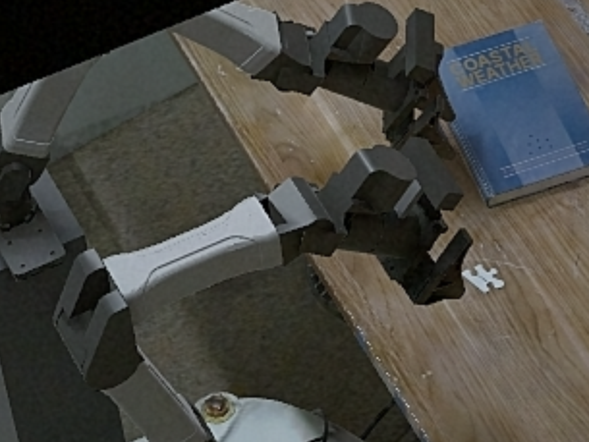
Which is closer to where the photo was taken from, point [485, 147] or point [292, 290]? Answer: Should be point [485, 147].
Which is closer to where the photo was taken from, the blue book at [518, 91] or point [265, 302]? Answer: Should be the blue book at [518, 91].
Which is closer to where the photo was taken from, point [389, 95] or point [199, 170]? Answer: Should be point [389, 95].
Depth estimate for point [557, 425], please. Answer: It's 422 centimetres away.
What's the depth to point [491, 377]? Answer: About 427 centimetres from the camera.
